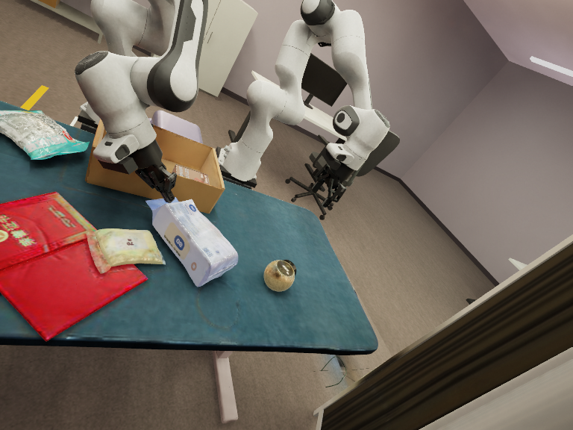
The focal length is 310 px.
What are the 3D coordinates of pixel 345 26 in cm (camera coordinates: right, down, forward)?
(18.7, -60.0, 98.1)

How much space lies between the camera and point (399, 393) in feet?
3.646

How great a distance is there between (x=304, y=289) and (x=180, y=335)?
0.452 metres

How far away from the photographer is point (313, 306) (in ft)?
3.188

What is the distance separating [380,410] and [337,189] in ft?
2.752

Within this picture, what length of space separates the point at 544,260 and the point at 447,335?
1.287 ft

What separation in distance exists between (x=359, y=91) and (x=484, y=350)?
90.8 centimetres

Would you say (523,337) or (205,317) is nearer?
(205,317)

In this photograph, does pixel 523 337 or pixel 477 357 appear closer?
pixel 523 337

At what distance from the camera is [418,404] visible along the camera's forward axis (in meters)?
0.997

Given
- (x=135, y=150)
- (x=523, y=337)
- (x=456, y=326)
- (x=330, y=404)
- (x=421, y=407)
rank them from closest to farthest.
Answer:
(x=135, y=150), (x=523, y=337), (x=421, y=407), (x=456, y=326), (x=330, y=404)

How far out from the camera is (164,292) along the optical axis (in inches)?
28.03

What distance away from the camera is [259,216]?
3.909ft

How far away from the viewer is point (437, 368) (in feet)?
3.377

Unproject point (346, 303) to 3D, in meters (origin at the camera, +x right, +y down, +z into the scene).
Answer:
(0.211, 0.311, 1.083)

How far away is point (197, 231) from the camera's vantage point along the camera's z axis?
767mm

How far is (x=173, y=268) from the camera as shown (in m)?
0.777
